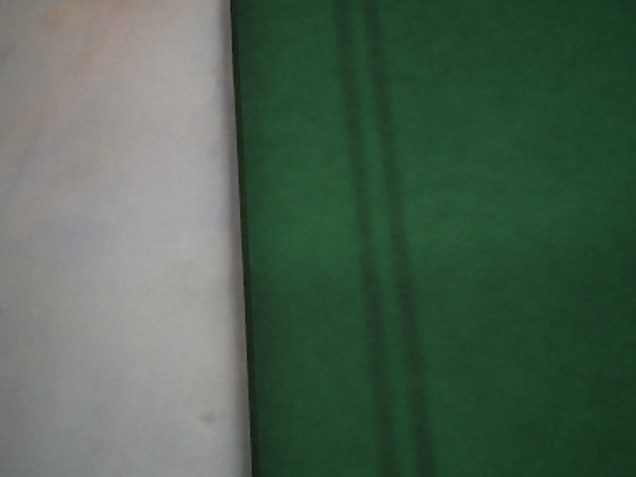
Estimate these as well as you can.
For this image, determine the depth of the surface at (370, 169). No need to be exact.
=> About 12 centimeters.
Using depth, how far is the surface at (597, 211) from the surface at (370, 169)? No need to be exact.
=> About 3 centimeters.
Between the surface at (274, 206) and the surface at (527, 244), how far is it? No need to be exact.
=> About 3 centimeters.
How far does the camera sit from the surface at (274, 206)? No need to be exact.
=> About 12 centimeters.
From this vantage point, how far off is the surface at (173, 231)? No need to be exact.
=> About 12 centimeters.
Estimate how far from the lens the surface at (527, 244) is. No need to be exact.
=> About 11 centimeters.
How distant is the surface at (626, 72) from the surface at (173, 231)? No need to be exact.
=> About 6 centimeters.
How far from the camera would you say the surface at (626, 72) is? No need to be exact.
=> About 12 centimeters.
